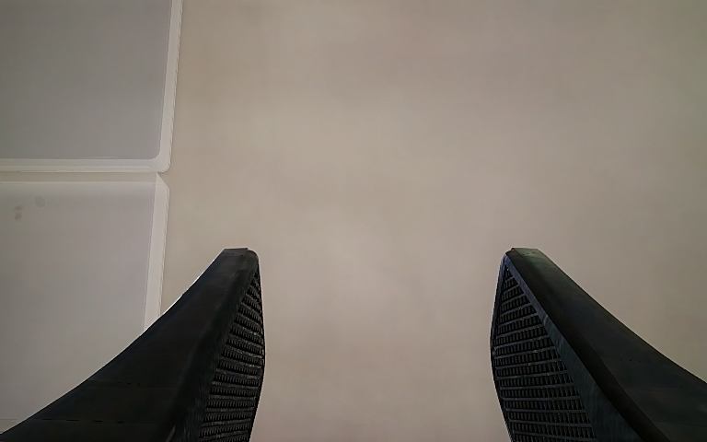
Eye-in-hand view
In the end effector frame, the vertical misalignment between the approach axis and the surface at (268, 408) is one hundred four millimetres down.
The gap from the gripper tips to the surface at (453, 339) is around one hundred thirty-one millimetres.
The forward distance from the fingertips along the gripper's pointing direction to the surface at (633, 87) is one hundred sixty-one millimetres.
